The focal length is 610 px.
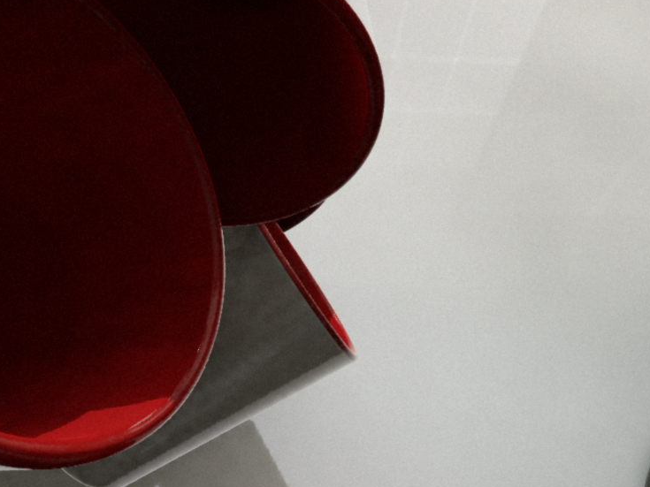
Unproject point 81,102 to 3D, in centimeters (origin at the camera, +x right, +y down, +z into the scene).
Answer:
(-5.5, -3.2, 13.7)

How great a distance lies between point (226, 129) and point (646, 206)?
0.388m

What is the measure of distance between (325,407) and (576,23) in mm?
432

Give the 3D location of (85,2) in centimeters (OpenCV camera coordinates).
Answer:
(-4.7, -4.7, 11.8)

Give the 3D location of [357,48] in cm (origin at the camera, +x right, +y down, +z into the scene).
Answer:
(0.7, -4.2, 13.1)

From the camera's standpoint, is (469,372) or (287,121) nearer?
(287,121)

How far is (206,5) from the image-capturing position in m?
0.227

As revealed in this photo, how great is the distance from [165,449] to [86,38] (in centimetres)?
15.6

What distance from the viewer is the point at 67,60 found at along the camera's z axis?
0.423 feet

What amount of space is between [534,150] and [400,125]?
0.360 ft

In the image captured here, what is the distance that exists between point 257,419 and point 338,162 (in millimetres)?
245

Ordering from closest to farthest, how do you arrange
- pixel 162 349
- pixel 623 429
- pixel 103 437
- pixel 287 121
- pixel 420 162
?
pixel 103 437 → pixel 162 349 → pixel 287 121 → pixel 623 429 → pixel 420 162

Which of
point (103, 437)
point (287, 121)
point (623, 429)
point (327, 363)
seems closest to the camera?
point (103, 437)

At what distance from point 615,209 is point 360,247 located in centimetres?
20.0

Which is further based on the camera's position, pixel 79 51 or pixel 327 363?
pixel 327 363

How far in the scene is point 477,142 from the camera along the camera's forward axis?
489mm

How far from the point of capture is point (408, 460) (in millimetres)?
362

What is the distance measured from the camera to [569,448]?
0.372 meters

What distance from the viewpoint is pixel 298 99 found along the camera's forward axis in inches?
7.67

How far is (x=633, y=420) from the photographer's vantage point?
383 mm

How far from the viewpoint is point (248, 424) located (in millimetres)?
367

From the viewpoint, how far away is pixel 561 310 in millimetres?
418

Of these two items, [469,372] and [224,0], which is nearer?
[224,0]
